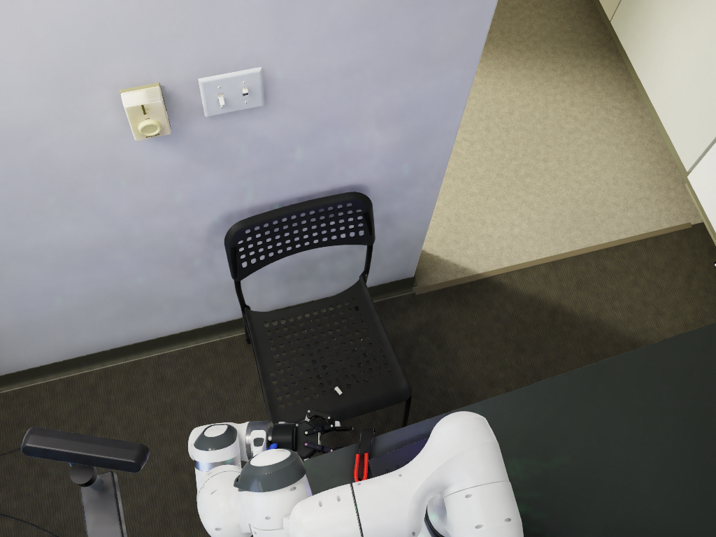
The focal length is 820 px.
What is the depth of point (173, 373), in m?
2.539
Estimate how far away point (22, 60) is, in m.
1.305
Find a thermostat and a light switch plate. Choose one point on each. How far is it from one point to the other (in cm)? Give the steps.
Thermostat: at (149, 113), depth ~ 145.9 cm
Light switch plate: at (233, 91), depth ~ 151.8 cm
Gap across the image ~ 15.0 cm
Depth gap = 151.8 - 145.9 = 5.9 cm
Distance = sqrt(gap across the image**2 + depth gap**2) = sqrt(15.0**2 + 5.9**2) = 16.1 cm
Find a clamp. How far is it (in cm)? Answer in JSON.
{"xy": [366, 444], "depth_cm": 169.2}
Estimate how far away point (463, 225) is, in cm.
281.7
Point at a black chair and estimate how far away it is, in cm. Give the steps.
Pixel: (345, 402)
Edge pixels: (246, 337), (376, 309)
Size in the image = sqrt((376 - 246)**2 + (337 - 309)**2) = 133 px
Physical size ~ 35.4 cm
Depth = focal length * physical size / size in the image = 820 * 35.4 / 133 = 218.3 cm
